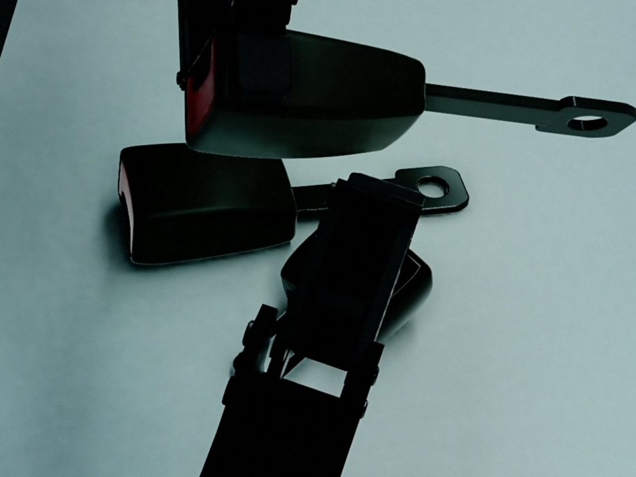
Tell me how much more distant pixel (589,59) is than pixel (116,420).
a: 175 mm
b: 95 mm
c: 28 mm
d: 52 mm
a

How far off is the black seat belt buckle seen at (326,74) from whoever took this picture?
a: 502 mm
b: 357 mm
a

How far from pixel (373,331) is the black seat belt buckle seen at (326,74)?
a: 118 mm
b: 215 mm
b

Depth estimate for pixel (157,118), please.
a: 748 mm
b: 1539 mm
c: 3166 mm
a

For this image, is pixel (441,364) less than 900 mm away from the camera?
a: Yes
b: No
a

Does pixel (373,331) or pixel (450,328) sit farther from the camera?
a: pixel (450,328)
b: pixel (373,331)
a

